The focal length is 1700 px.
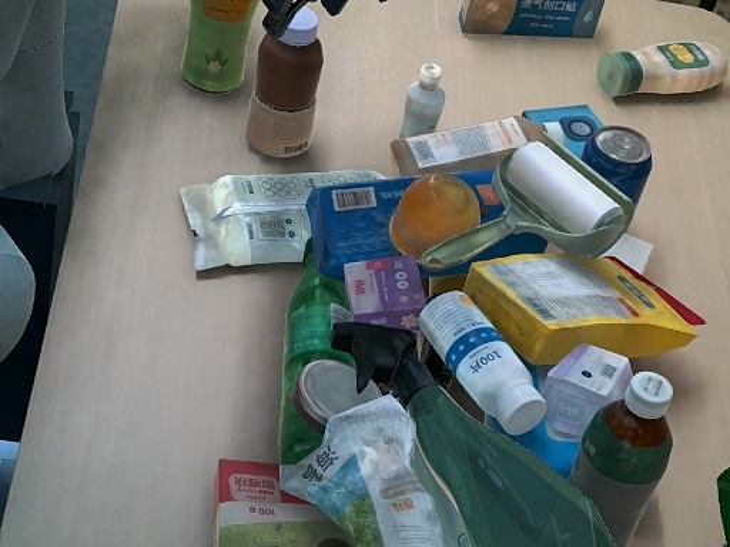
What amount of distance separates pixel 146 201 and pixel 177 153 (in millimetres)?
81

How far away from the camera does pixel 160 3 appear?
5.907ft

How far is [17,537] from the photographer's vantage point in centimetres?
125.8

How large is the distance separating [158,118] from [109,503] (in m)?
0.485

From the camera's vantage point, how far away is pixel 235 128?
65.61 inches

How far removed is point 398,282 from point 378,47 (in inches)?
19.14

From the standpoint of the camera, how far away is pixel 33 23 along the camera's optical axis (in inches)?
56.67

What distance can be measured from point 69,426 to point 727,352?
1.995ft

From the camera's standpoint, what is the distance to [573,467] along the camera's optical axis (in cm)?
126.3

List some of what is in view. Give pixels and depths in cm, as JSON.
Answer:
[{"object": "dark green translucent bottle", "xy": [548, 514], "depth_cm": 119.4}, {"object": "brown bottle", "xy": [291, 106], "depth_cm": 160.1}, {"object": "lint roller", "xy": [568, 188], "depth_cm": 144.6}]

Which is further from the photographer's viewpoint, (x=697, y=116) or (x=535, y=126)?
(x=697, y=116)

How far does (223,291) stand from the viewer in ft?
4.900

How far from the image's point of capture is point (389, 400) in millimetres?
1310

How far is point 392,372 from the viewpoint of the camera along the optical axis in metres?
1.350

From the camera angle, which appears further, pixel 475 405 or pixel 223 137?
pixel 223 137

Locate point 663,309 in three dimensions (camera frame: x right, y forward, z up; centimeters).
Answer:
(26.1, 148.3, -3.2)

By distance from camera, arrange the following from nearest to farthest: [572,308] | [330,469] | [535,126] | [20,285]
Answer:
1. [20,285]
2. [330,469]
3. [572,308]
4. [535,126]

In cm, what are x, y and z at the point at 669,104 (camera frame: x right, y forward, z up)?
(33.0, 183.7, 18.3)
